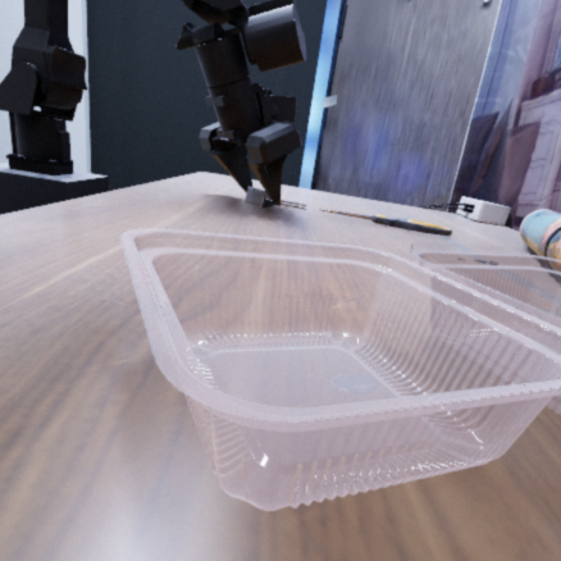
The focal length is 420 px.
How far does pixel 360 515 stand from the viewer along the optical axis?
100 millimetres

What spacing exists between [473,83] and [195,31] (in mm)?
1950

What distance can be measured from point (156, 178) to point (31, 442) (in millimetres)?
2240

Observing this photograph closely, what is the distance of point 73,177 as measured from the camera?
0.642 meters

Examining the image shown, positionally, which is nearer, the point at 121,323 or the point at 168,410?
the point at 168,410

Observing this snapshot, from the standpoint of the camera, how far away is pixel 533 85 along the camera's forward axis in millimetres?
960

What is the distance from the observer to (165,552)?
84mm

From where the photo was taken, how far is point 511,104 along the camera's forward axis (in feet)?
3.446

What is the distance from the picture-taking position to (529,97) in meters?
0.969

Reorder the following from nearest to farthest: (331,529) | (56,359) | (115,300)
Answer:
(331,529) < (56,359) < (115,300)

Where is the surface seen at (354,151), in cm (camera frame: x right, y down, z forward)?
(37.6, -63.5, 217.9)

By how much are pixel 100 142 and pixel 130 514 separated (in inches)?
93.23

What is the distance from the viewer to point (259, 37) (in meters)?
0.512

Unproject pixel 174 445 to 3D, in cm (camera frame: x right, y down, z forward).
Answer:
(-3.0, 4.8, 11.7)

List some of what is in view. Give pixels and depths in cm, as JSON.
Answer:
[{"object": "scissors", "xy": [413, 223], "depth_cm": 63.3}, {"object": "white power outlet box", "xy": [483, 214], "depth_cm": 96.2}, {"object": "clear clamshell container", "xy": [455, 351], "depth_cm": 15.7}]

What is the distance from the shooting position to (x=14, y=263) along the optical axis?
246 mm

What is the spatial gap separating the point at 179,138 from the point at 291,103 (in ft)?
5.569

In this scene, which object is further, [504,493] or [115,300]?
[115,300]
